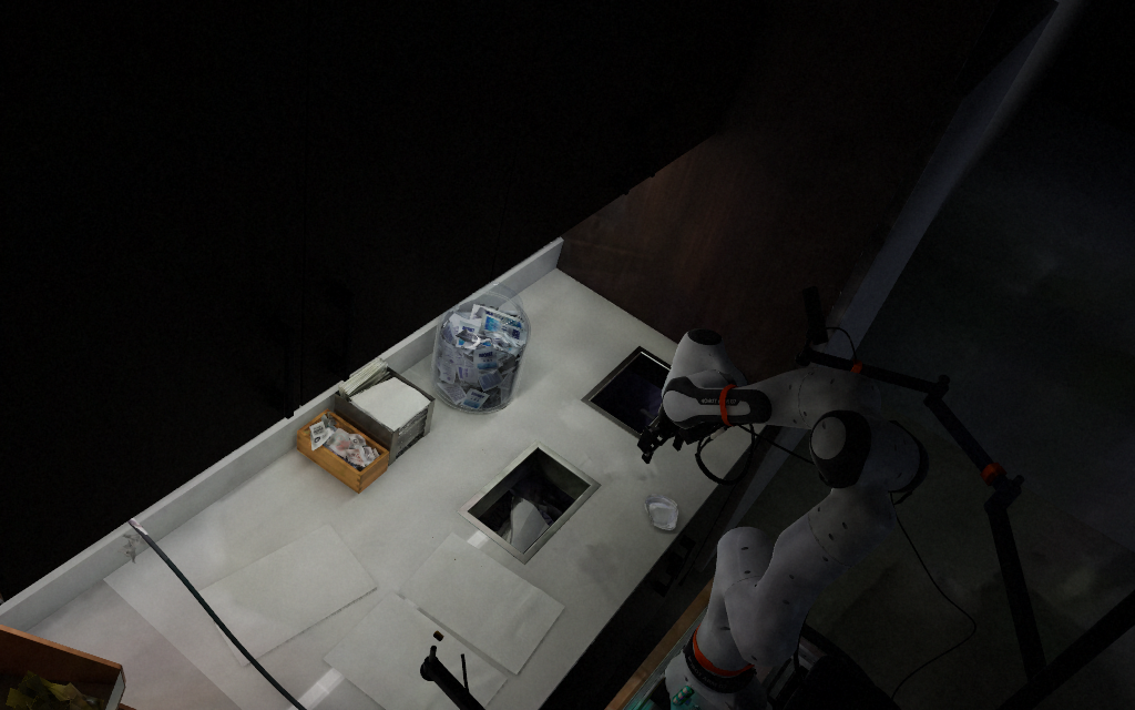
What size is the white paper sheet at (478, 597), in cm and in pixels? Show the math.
True size ≈ 27.8 cm
Edges: (426, 560), (540, 641)
Apparent size = sqrt((540 - 426)^2 + (641 - 560)^2) = 140 px
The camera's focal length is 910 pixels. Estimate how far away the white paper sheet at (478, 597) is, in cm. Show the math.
Depth = focal length * true size / apparent size = 910 * 27.8 / 140 = 180.7 cm
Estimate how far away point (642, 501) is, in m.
2.060
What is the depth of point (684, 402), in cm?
172.4
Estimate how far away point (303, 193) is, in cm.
102.1
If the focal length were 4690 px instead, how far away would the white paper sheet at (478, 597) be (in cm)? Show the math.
Depth = focal length * true size / apparent size = 4690 * 27.8 / 140 = 931.3 cm
